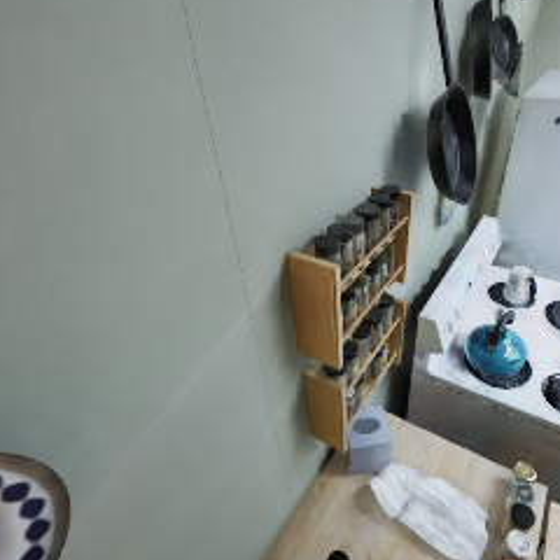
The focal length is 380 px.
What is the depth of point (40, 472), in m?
0.348
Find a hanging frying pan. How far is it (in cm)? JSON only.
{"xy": [453, 183], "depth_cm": 99.7}
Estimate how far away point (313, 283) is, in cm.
63.3
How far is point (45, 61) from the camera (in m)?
0.292
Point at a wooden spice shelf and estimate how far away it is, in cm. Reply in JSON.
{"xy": [327, 337], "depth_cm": 69.0}
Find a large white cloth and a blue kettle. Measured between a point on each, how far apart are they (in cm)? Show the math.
Large white cloth: at (430, 507), depth ≈ 94.1 cm
Blue kettle: at (477, 341), depth ≈ 128.9 cm
Gap in the image plane ≈ 42.8 cm
Depth gap = 128.9 − 94.1 = 34.8 cm
Straight-line distance = √(gap in the image plane² + depth gap²) = √(42.8² + 34.8²) = 55.2 cm
